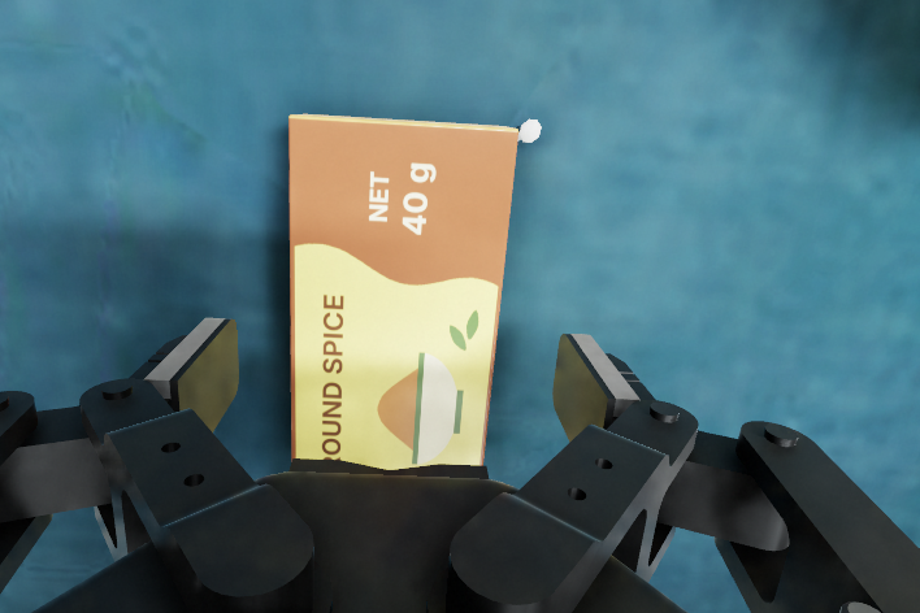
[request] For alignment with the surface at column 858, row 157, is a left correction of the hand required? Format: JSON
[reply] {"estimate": false}
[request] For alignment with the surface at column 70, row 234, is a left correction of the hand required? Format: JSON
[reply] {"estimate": true}
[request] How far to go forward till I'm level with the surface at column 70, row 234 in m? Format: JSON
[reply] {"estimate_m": 0.026}
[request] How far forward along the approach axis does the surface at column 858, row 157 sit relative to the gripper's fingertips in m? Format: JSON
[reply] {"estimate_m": 0.026}
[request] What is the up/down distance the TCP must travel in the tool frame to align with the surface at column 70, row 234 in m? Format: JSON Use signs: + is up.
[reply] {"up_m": 0.027}
